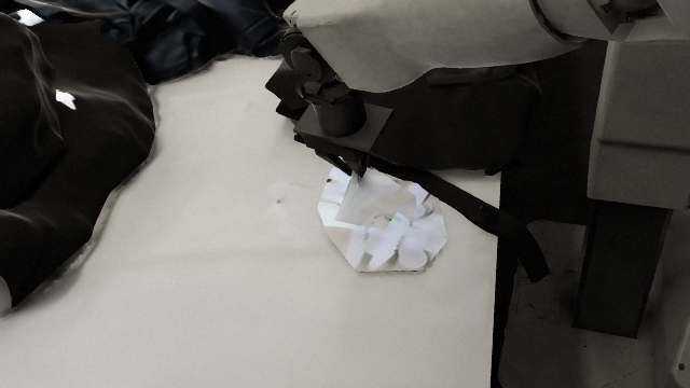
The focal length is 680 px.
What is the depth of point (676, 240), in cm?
130.6
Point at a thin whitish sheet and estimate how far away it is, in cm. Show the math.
Location: (374, 195)
Edge pixels: (345, 190), (412, 216)
Size in pixels = sqrt((412 - 345)^2 + (216 - 190)^2) = 72 px
True size ≈ 9.6 cm
Depth = focal length * true size / size in pixels = 680 * 9.6 / 72 = 90.7 cm
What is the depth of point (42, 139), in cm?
94.4
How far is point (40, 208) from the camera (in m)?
0.903
